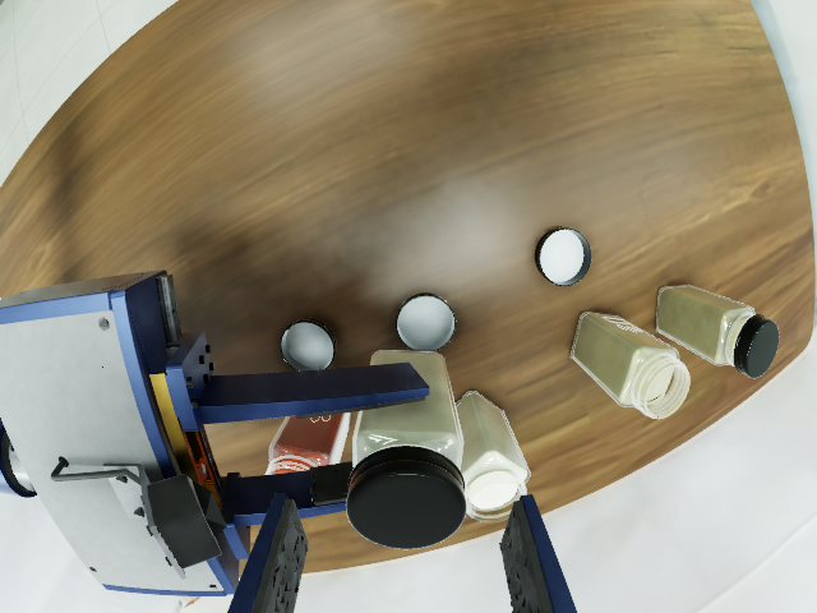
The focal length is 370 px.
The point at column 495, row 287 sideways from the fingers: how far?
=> right 64 mm
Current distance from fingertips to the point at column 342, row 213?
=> 201 mm
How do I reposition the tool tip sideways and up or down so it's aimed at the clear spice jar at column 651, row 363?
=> right 139 mm and up 4 mm
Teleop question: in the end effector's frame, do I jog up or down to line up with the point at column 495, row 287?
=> up
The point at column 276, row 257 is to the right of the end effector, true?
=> no
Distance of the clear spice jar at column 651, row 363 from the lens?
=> 174 mm
